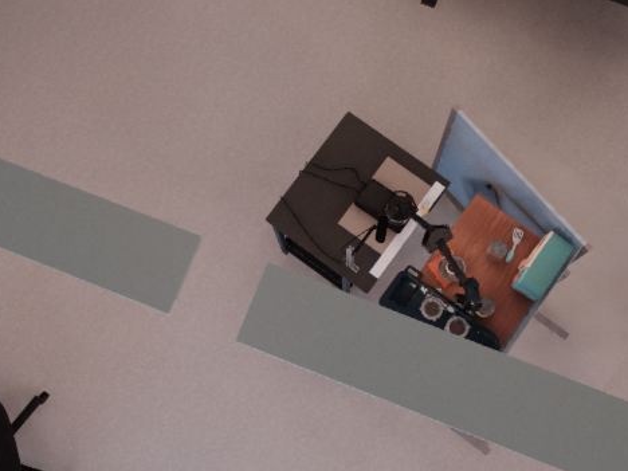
what is distance of the spot at pixel column 471, row 10 to the camera
(in m)
Answer: 4.37 m.
Am I right that the spot at pixel column 82, row 176 is closer to the camera than the spot at pixel column 440, row 240, or not? True or false?
Answer: False.
What distance is there between the spot at pixel column 574, row 81 and the spot at pixel column 440, row 240, in m?
Answer: 1.59 m.
how far is it the spot at pixel column 175, row 354 to the spot at pixel column 134, row 200
(in m)
Answer: 0.73 m.
I'd like the distance from the camera to the spot at pixel column 574, row 81. (in m)
Answer: 4.28 m.
How much distance separates the camera from the spot at pixel column 134, row 200, in m?
Answer: 4.24 m.
does the spot at pixel column 175, row 354 sit further than 7.5 m away from the lens
True or false?
Answer: False.
